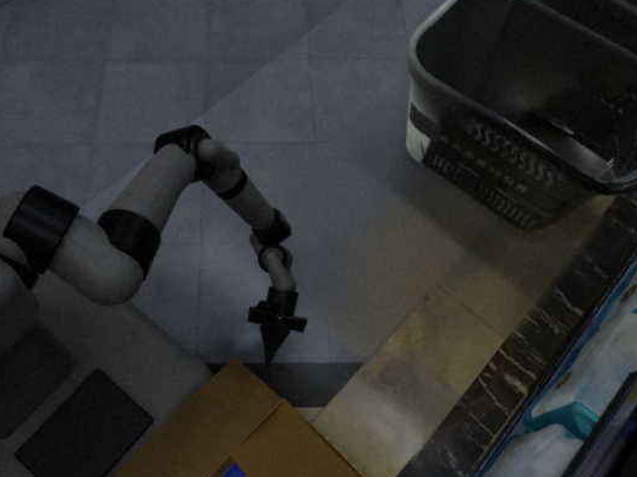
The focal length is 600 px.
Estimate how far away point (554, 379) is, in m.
1.192
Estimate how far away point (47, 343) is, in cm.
86.5
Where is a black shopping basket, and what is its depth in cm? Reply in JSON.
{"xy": [515, 62], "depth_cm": 149.6}
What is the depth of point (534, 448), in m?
0.973
